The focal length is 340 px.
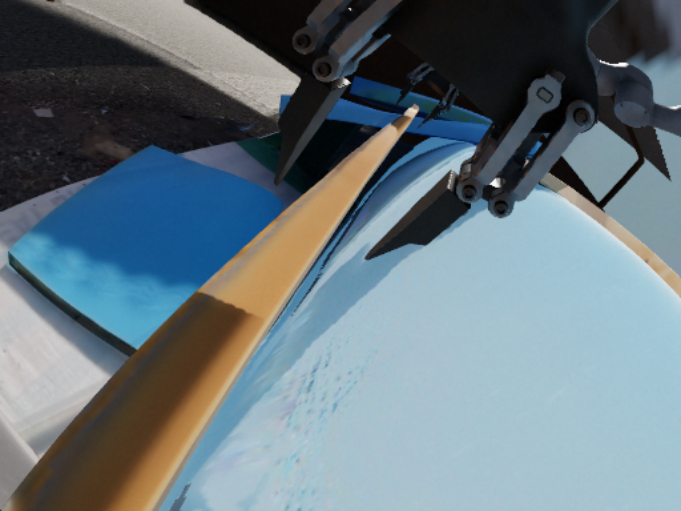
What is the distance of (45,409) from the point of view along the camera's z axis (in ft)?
0.971

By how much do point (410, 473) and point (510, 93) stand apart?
157mm

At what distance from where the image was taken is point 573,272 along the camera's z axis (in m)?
0.196

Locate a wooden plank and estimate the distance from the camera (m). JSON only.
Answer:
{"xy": [226, 321], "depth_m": 0.079}

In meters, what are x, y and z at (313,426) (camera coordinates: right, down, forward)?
(-0.018, 0.112, 0.206)

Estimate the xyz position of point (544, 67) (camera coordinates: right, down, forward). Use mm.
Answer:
(63, -58, 81)

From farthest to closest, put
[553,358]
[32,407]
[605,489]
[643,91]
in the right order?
[643,91] > [32,407] > [553,358] > [605,489]

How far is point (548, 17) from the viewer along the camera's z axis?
71 millimetres

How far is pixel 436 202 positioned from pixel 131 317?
1.583ft

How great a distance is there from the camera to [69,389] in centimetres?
34.1

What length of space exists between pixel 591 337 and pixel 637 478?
0.278 feet

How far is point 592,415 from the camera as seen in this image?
0.346 ft

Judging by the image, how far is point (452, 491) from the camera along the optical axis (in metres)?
0.112

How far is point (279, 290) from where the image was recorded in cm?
9.7

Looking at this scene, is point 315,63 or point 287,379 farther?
point 287,379

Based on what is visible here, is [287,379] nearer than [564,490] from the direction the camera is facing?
No

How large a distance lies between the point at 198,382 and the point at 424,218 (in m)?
0.102

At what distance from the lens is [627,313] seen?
143 mm
